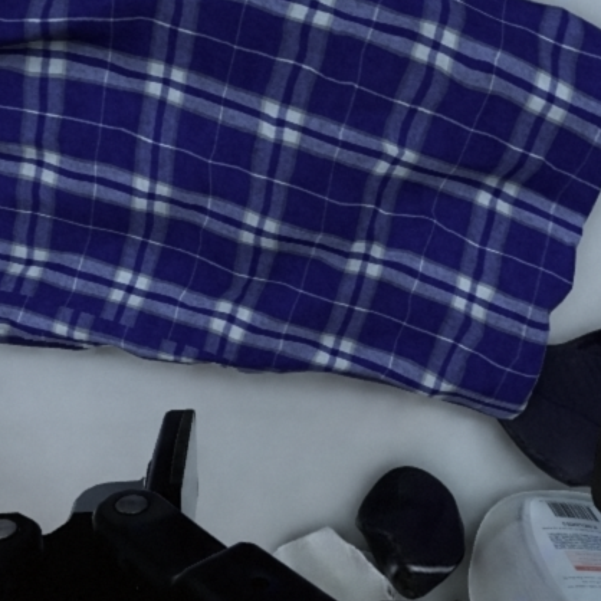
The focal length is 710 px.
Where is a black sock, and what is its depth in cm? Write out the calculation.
Pixel: (393, 512)
Opposite edges: (378, 481), (449, 576)
Size in the image = √((449 - 378)² + (576 - 481)²) = 119 px
Actual size ≈ 7.8 cm
Distance = focal length × actual size / size in the image = 710 × 7.8 / 119 = 46.5 cm
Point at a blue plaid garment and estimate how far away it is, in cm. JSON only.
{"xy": [367, 199], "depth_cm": 44.7}
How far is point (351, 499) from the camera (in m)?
0.525
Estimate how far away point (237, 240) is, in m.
0.451
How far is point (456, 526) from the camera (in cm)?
49.3
